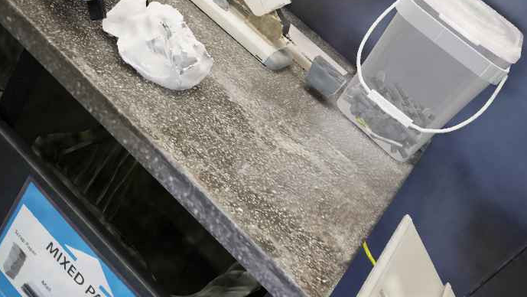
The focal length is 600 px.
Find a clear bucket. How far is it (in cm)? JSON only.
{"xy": [388, 91], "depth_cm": 95.5}
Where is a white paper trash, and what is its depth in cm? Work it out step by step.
Position in the image: (155, 65)
Edge pixels: (115, 6), (203, 78)
Apparent span = √((203 − 115)² + (78 − 6)²) = 114 px
Actual span ≈ 14.9 cm
Depth = focal length × actual span ÷ apparent span = 600 × 14.9 ÷ 114 = 78.4 cm
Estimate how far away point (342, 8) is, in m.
1.206
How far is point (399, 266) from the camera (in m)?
0.654
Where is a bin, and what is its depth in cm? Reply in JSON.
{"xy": [63, 155], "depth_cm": 92.2}
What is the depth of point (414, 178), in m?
1.208
